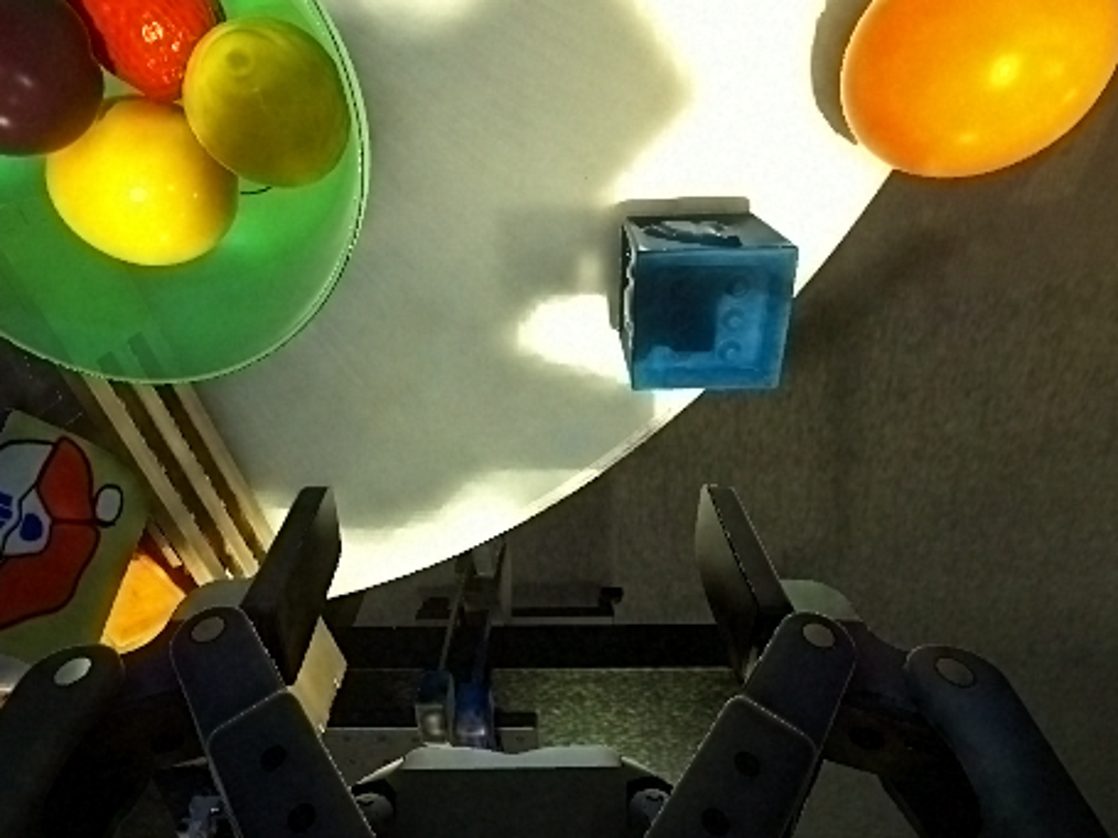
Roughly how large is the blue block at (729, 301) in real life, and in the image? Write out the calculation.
Real span ≈ 6.5 cm
Endpoints: (619, 301), (790, 301)
Span in pixels = 790 - 619 = 171 px
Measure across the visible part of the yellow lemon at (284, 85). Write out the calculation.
Real span ≈ 5.0 cm
Endpoints: (213, 157), (324, 46)
Span in pixels = sqrt((324 - 213)^2 + (157 - 46)^2) = 157 px
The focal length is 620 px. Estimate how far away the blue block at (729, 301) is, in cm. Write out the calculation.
Distance = focal length * real span / span in pixels = 620 * 6.5 / 171 = 23.6 cm
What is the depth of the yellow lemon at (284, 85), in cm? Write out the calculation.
Distance = focal length * real span / span in pixels = 620 * 5.0 / 157 = 19.7 cm
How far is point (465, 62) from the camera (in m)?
0.239
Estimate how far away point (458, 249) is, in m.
0.270
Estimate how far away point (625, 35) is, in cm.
23.3
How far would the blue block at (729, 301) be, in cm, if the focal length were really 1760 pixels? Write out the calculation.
Distance = focal length * real span / span in pixels = 1760 * 6.5 / 171 = 66.9 cm
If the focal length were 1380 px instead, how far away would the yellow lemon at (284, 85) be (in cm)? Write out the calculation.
Distance = focal length * real span / span in pixels = 1380 * 5.0 / 157 = 43.9 cm
